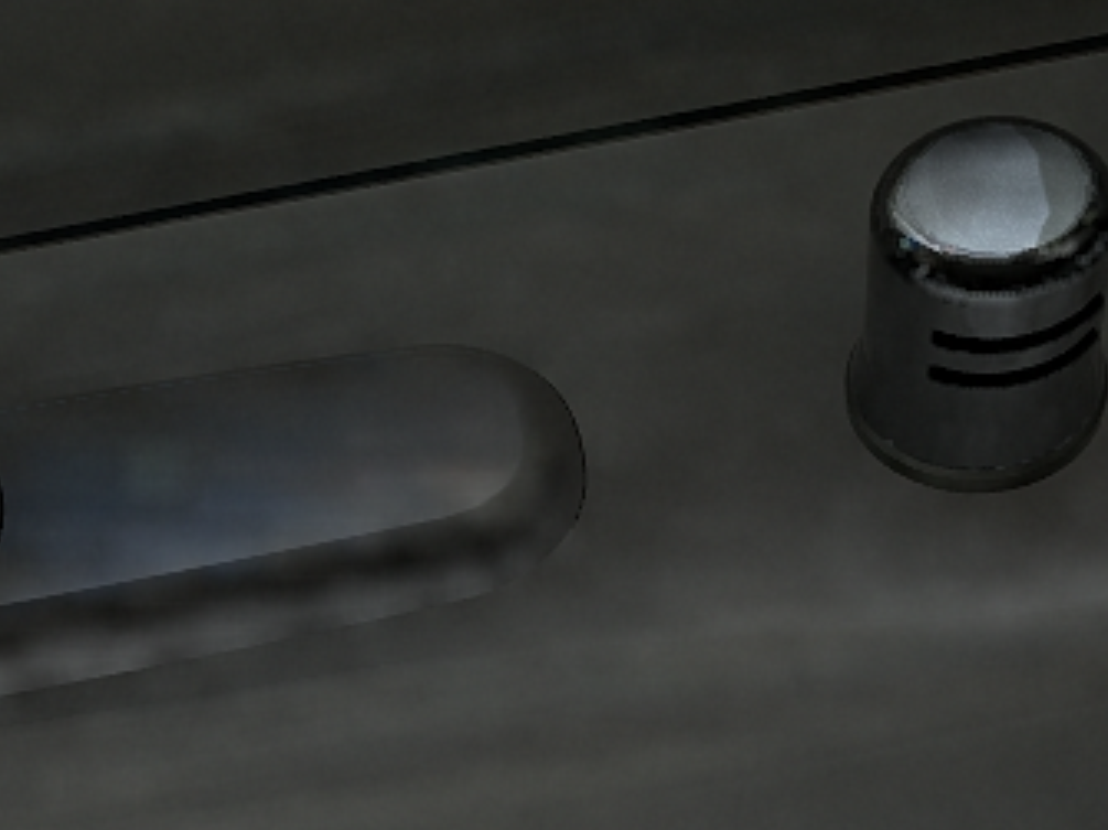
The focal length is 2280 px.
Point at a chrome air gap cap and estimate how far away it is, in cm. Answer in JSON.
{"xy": [997, 322], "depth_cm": 37.5}
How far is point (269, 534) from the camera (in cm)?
41.4
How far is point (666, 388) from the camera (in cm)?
43.3
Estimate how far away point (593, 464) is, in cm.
42.6
